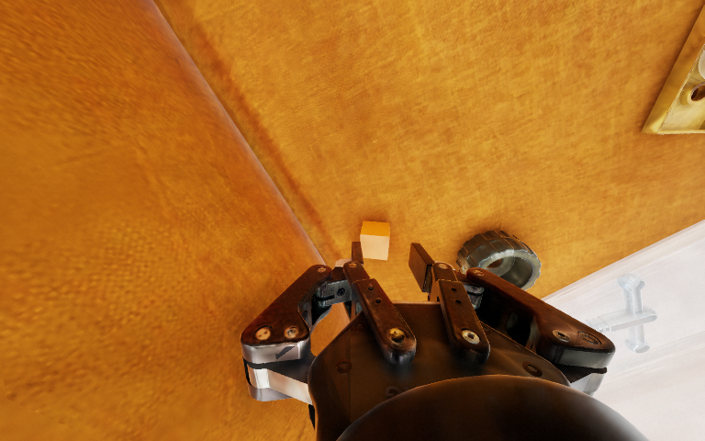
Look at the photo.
Depth of the orange cube at (373, 231) from the viewer in centimeters? Tell me briefly.
18.1 centimetres from the camera.
Which of the spot at (72, 380) and the spot at (247, 410) is at the greater distance from the camera? Tell me briefly.
It would be the spot at (247, 410).
Compute the depth of the spot at (305, 196) in camera coordinates. Report lengths in centimeters. Tell me briefly.
19.8 centimetres or so.
The spot at (88, 435): more than 3 centimetres from the lens or not?
yes
How far back from the lens is the spot at (520, 273) in centimeters? Tell me briefly.
18.8 centimetres from the camera.
Could you estimate how far the spot at (106, 144) is from the camera in centimeters? Tell me briefly.
Its depth is about 7.6 centimetres.
